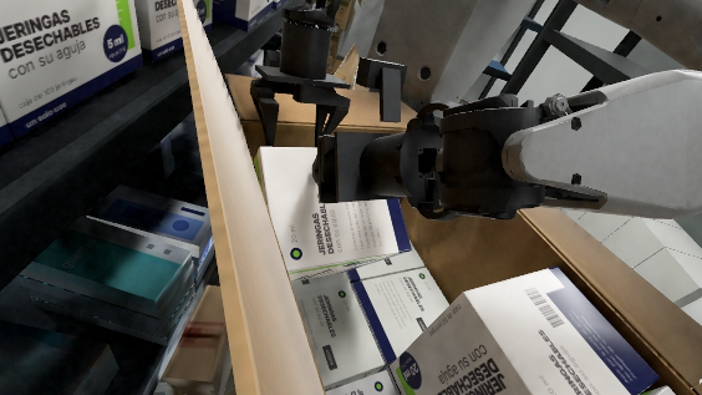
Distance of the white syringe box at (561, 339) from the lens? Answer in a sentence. The white syringe box at (561, 339) sits 0.344 meters from the camera.
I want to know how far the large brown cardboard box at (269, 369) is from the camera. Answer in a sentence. Looking through the camera, the large brown cardboard box at (269, 369) is about 0.075 meters away.
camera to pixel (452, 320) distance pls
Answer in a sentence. Pixel (452, 320) has a depth from the camera of 0.369 meters.
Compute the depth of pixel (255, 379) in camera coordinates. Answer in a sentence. The range from the camera to pixel (255, 379) is 0.060 meters.
